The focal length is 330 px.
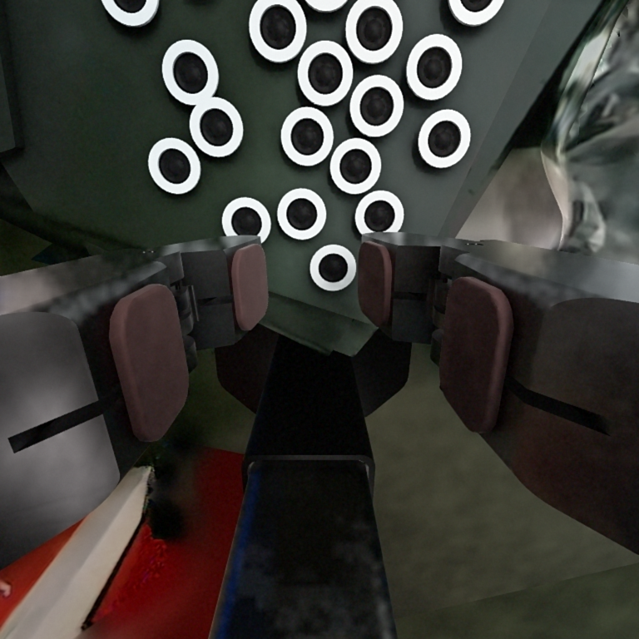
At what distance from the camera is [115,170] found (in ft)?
0.60

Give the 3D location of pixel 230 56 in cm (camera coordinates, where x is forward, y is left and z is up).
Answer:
(16.5, 4.4, 13.1)

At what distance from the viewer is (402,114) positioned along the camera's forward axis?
0.17 meters

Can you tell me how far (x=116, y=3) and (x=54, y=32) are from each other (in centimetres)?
3.6

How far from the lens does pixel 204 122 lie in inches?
6.69

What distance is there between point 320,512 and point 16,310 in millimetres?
305

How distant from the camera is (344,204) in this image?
18.8cm

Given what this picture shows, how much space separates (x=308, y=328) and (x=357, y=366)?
685 mm

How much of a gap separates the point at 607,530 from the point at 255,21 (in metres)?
0.21

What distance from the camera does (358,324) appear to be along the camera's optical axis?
246 millimetres

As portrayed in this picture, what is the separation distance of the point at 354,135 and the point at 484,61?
0.07 m

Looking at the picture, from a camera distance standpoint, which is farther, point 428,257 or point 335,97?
point 335,97

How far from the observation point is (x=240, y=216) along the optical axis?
0.608ft

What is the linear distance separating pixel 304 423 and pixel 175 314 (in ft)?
1.14

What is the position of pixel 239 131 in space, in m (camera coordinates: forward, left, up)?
(0.170, 0.041, 0.096)

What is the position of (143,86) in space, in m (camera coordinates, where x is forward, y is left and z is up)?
(0.169, 0.090, 0.119)

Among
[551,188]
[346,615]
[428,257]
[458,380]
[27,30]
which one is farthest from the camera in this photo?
[551,188]

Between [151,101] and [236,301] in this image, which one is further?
[151,101]

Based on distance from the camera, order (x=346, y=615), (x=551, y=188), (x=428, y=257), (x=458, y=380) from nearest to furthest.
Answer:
(x=458, y=380)
(x=428, y=257)
(x=346, y=615)
(x=551, y=188)

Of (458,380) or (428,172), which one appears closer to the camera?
(458,380)

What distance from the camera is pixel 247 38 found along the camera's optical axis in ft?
0.54

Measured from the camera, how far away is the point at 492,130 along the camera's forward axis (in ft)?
0.63

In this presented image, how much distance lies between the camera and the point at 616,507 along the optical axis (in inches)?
1.88
